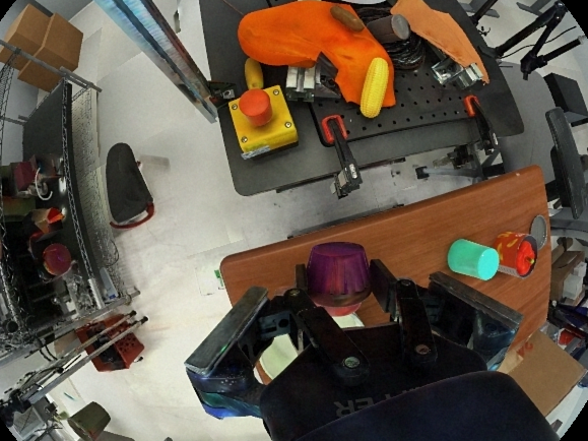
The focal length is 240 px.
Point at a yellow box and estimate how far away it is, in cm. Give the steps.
Location: (260, 136)
Endpoints: (235, 130), (289, 112)
Apparent size = √((289 − 235)² + (130 − 112)²) = 57 px
True size ≈ 7.1 cm
Depth = focal length × true size / apparent size = 240 × 7.1 / 57 = 29.9 cm
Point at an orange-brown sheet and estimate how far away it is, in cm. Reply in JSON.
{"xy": [418, 16], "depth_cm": 25.9}
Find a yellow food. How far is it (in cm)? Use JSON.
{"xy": [368, 100], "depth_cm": 28.6}
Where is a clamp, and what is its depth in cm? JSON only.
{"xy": [486, 127], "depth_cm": 28.0}
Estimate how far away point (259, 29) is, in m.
0.252
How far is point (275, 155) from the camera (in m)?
0.341
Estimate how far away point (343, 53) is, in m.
0.287
